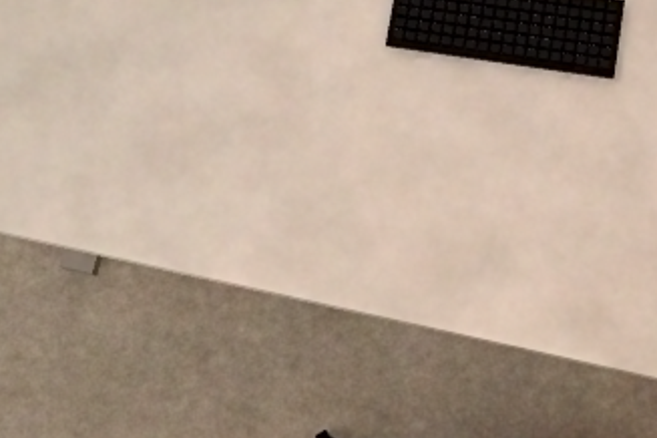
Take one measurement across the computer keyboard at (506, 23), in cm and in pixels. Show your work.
Physical span ≈ 35.8 cm
Edge pixels: (391, 7), (618, 39)
Span in the image = sqrt((618 - 391)^2 + (39 - 7)^2) = 229 px
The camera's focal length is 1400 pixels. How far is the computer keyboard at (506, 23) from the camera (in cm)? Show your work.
Depth = focal length * physical span / span in the image = 1400 * 35.8 / 229 = 218.9 cm
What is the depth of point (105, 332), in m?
2.827
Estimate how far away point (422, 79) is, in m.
2.180
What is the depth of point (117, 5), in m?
2.206
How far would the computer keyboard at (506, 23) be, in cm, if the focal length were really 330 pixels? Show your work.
Depth = focal length * physical span / span in the image = 330 * 35.8 / 229 = 51.6 cm
